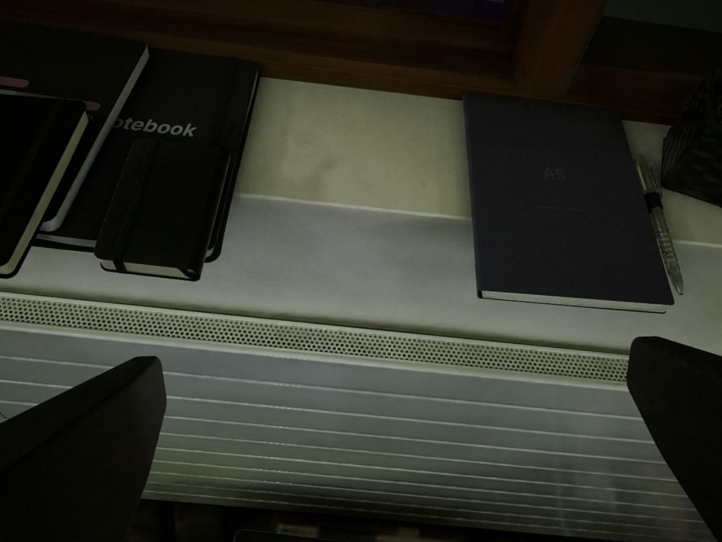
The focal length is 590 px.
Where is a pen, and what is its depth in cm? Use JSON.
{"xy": [674, 268], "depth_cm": 44.2}
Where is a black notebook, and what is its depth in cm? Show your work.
Pixel: (155, 179)
Opposite edges: (117, 183), (217, 208)
Apparent size = sqrt((217 - 117)**2 + (208 - 183)**2) = 103 px
Real size ~ 7.0 cm
Distance from the camera = focal length * real size / apparent size = 590 * 7.0 / 103 = 40.1 cm
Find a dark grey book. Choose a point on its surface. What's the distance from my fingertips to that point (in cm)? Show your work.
Where the fingertips would meet: pixel (398, 374), depth ~ 11.0 cm
Dark grey book: pixel (580, 166), depth ~ 49.1 cm
Ahead = object depth - fingertip depth = 49.1 - 11.0 = 38.1 cm
Right of the fingertips ~ 17.4 cm
Down from the fingertips ~ -10.6 cm
Distance = sqrt(ahead**2 + right**2 + down**2) = sqrt(38.1**2 + 17.4**2 + (-10.6)**2) = 43.2 cm
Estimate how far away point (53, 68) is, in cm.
47.4
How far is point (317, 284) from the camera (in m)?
0.56
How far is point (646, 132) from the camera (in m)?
0.54
